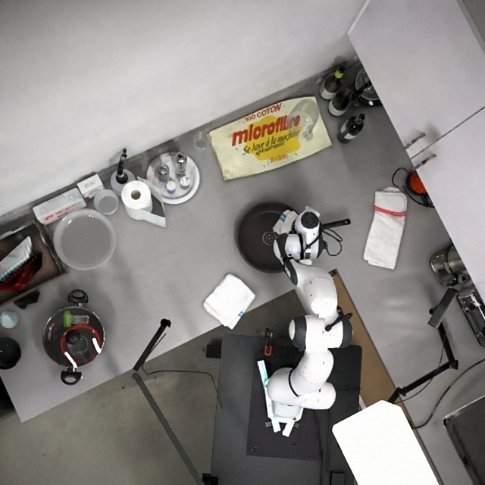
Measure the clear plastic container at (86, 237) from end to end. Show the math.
Actual size ≈ 25.9 cm
Edge pixels: (53, 239), (116, 239)
Size in pixels = 116 - 53 = 63 px
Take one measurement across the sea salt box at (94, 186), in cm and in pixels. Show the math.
Actual size ≈ 9.5 cm
Edge pixels: (81, 193), (102, 182)
Size in pixels = sqrt((102 - 81)^2 + (193 - 182)^2) = 24 px
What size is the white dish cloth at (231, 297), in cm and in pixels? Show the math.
Actual size ≈ 19.2 cm
Edge pixels: (216, 318), (243, 282)
Size in pixels = sqrt((243 - 216)^2 + (318 - 282)^2) = 45 px
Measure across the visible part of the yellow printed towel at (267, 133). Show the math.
Actual size ≈ 26.4 cm
Edge pixels: (259, 110), (279, 166)
Size in pixels = sqrt((279 - 259)^2 + (166 - 110)^2) = 59 px
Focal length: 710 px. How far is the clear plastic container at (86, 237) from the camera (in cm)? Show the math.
Distance from the camera = focal length * actual size / size in pixels = 710 * 25.9 / 63 = 291.9 cm
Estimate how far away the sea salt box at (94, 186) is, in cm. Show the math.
Distance from the camera = focal length * actual size / size in pixels = 710 * 9.5 / 24 = 281.0 cm
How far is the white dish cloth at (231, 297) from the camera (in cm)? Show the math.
Distance from the camera = focal length * actual size / size in pixels = 710 * 19.2 / 45 = 302.9 cm
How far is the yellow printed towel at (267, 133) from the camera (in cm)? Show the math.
Distance from the camera = focal length * actual size / size in pixels = 710 * 26.4 / 59 = 317.7 cm
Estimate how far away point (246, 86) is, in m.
2.787
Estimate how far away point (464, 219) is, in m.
2.505
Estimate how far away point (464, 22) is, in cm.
196.0
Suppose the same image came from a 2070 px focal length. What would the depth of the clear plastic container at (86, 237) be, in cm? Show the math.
Distance from the camera = focal length * actual size / size in pixels = 2070 * 25.9 / 63 = 851.0 cm
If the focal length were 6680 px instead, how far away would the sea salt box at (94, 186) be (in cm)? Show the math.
Distance from the camera = focal length * actual size / size in pixels = 6680 * 9.5 / 24 = 2644.2 cm
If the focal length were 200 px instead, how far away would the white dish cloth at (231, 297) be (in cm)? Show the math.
Distance from the camera = focal length * actual size / size in pixels = 200 * 19.2 / 45 = 85.3 cm
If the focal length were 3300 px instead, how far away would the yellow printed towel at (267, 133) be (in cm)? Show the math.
Distance from the camera = focal length * actual size / size in pixels = 3300 * 26.4 / 59 = 1476.6 cm
